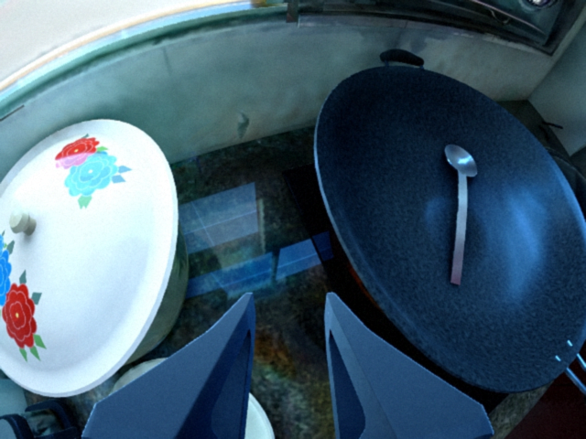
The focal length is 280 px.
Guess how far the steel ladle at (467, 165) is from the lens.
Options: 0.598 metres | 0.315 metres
0.315 metres
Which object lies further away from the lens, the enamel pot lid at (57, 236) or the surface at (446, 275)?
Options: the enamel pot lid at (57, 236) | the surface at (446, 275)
the surface at (446, 275)
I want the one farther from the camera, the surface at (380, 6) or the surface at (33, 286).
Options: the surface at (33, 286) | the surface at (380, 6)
the surface at (380, 6)
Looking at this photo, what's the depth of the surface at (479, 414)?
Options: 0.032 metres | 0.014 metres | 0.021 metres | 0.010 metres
0.032 metres
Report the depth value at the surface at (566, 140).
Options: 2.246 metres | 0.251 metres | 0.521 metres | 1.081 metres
0.521 metres
